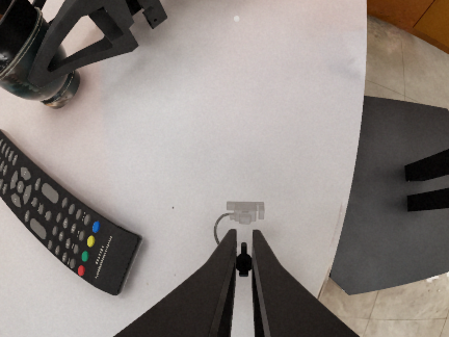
gap between jaw tips and the black remote control at (x=72, y=215)?
1: 11.5 cm
2: 1.4 cm
3: 2.8 cm
4: 5.7 cm
1
